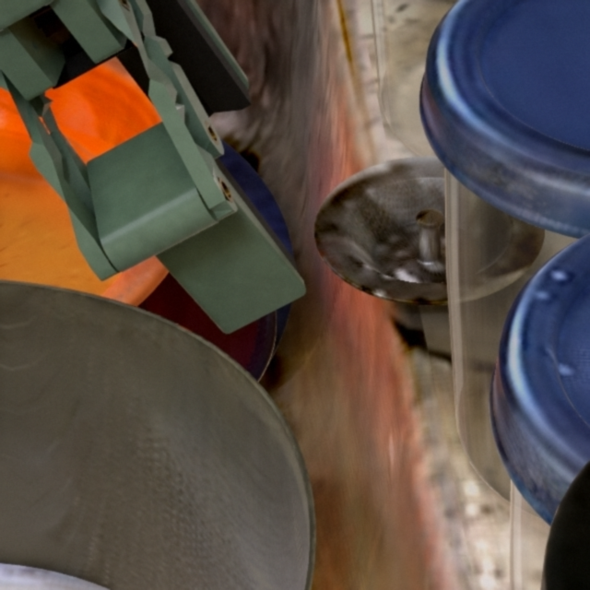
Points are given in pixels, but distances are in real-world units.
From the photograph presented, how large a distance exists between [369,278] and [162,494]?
0.07 metres

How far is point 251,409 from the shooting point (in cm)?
45.6

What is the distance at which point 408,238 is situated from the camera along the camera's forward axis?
54.2cm

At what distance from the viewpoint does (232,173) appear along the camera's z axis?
2.290 ft

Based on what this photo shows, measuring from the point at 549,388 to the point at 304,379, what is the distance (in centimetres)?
29.5

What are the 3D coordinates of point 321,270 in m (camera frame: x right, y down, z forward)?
(0.008, -0.007, 0.644)

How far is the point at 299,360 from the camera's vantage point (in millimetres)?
648

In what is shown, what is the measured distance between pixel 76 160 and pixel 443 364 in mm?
108

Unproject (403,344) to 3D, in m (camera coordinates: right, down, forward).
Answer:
(0.027, 0.012, 0.517)

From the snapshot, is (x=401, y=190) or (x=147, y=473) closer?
(x=147, y=473)

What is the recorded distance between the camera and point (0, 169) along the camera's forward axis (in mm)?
693

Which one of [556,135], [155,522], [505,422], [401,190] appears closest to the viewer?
[505,422]

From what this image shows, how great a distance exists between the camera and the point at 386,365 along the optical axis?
52.5 cm

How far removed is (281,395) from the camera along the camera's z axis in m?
0.65

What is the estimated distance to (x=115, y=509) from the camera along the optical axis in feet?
1.69

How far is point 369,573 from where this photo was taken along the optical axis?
0.55 meters

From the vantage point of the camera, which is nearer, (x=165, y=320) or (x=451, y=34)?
(x=451, y=34)

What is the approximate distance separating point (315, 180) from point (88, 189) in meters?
0.20

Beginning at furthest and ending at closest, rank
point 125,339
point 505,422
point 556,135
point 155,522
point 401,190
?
1. point 401,190
2. point 155,522
3. point 125,339
4. point 556,135
5. point 505,422

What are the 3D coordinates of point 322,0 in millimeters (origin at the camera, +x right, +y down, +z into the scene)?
(8, -90, 641)

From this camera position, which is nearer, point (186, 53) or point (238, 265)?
point (238, 265)

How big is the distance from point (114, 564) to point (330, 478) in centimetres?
9.5

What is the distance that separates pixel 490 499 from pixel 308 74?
0.759 feet
